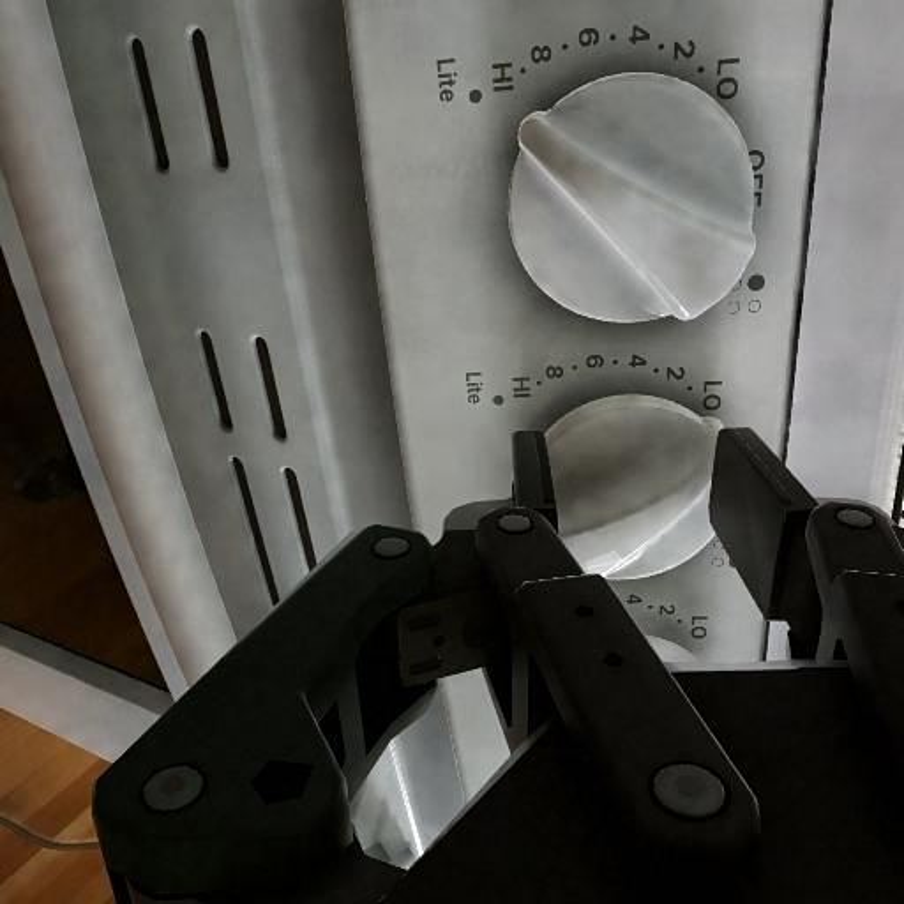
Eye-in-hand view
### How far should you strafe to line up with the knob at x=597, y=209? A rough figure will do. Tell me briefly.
Roughly 1 cm left.

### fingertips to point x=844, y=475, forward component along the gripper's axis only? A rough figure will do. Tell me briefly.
Around 3 cm to go.

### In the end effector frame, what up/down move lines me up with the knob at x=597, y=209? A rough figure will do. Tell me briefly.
The knob at x=597, y=209 is 5 cm up.

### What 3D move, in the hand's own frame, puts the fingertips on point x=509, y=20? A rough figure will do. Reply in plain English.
3 cm left, 9 cm up and 4 cm forward in the gripper frame.

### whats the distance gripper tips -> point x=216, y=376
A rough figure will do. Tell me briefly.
I estimate 14 cm.

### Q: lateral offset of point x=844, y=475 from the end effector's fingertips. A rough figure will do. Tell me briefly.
Should be 6 cm right.

